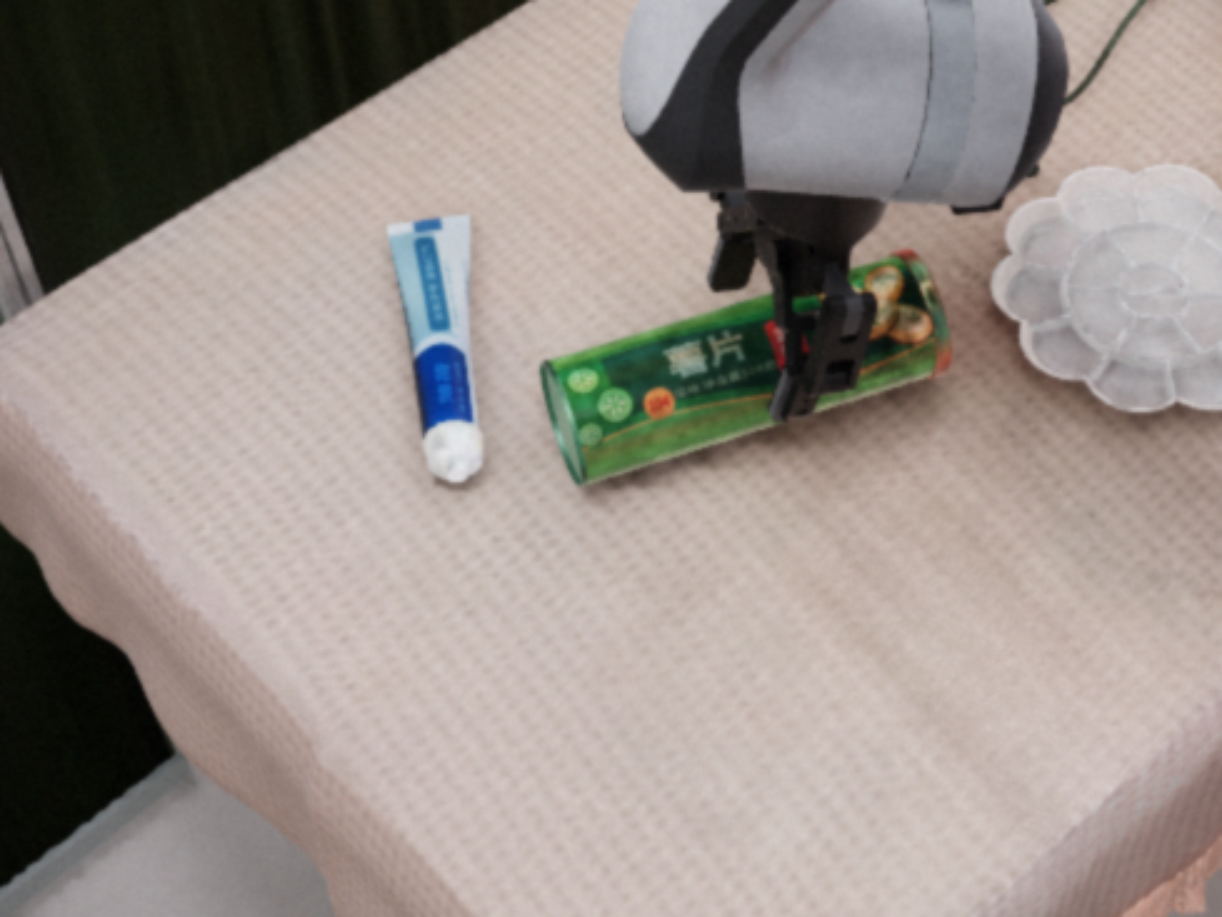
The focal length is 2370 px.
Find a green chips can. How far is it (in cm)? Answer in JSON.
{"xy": [685, 376], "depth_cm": 120.7}
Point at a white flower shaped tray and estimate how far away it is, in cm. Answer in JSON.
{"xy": [1105, 256], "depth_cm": 133.2}
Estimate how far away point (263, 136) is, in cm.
159.2
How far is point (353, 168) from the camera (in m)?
1.389
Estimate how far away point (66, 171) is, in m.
1.470
